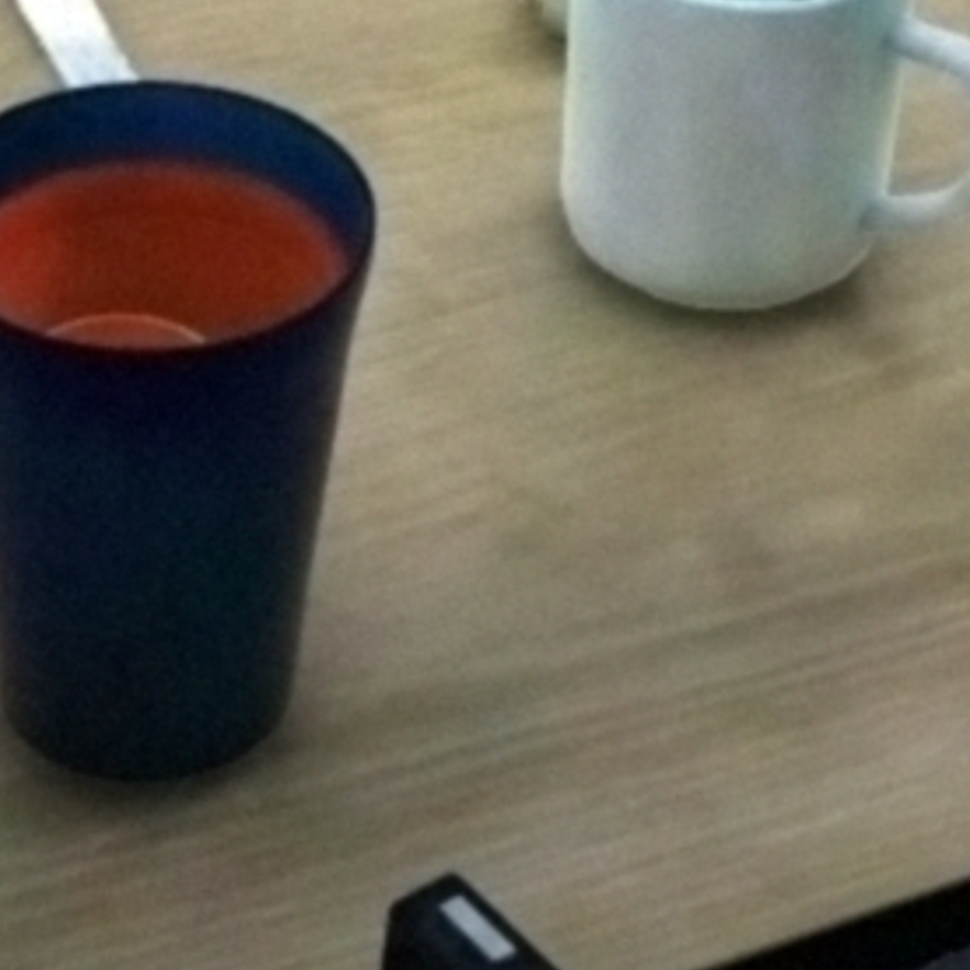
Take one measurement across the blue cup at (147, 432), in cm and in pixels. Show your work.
Actual span ≈ 13.7 cm
Edge pixels: (147, 81), (147, 783)
Span in pixels = 783 − 81 = 702 px
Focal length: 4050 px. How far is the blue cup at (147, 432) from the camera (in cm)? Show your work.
Depth = focal length × actual span ÷ span in pixels = 4050 × 13.7 ÷ 702 = 79.0 cm
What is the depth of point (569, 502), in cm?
87.9
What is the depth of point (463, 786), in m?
0.804
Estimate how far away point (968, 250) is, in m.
0.968
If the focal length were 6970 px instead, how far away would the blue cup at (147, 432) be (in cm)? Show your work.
Depth = focal length × actual span ÷ span in pixels = 6970 × 13.7 ÷ 702 = 136.0 cm
